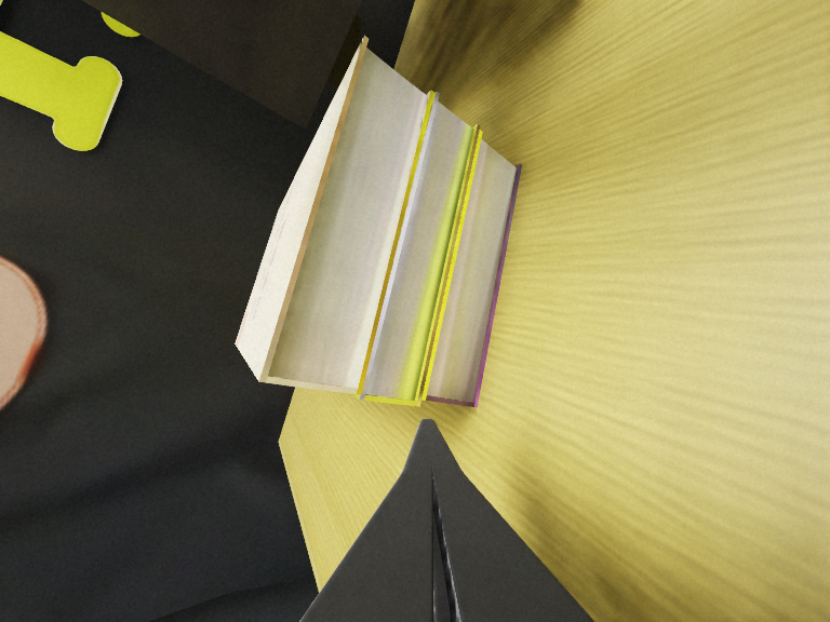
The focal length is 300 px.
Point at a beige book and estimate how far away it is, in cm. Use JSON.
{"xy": [343, 172], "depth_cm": 14.3}
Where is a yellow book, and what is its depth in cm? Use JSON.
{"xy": [426, 233], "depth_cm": 16.7}
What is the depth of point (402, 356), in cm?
15.7
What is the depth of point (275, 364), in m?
0.123
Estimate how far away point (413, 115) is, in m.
0.166
